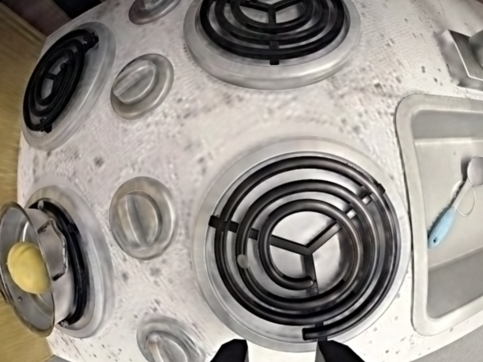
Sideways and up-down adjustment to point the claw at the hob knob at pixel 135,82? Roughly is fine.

Left by 10 centimeters / up by 16 centimeters.

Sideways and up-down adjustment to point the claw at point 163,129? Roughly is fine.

Left by 8 centimeters / up by 12 centimeters.

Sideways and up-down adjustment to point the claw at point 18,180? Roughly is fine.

Left by 27 centimeters / up by 9 centimeters.

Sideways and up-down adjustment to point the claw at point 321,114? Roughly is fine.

Right by 3 centimeters / up by 13 centimeters.

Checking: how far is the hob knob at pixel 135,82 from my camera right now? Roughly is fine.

12 centimeters.

